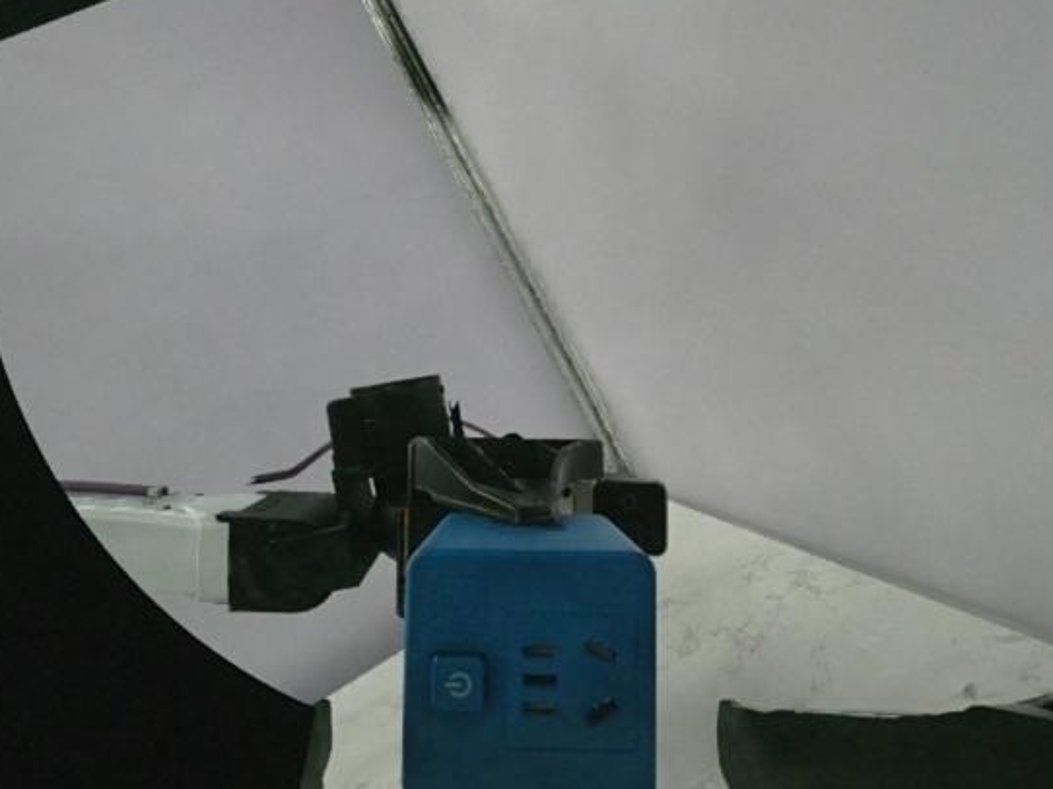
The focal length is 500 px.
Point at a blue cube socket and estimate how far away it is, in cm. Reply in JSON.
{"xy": [572, 725], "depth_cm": 11.6}
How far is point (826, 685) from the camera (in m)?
0.30
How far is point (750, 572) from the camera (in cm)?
43.8
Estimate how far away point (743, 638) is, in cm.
37.1
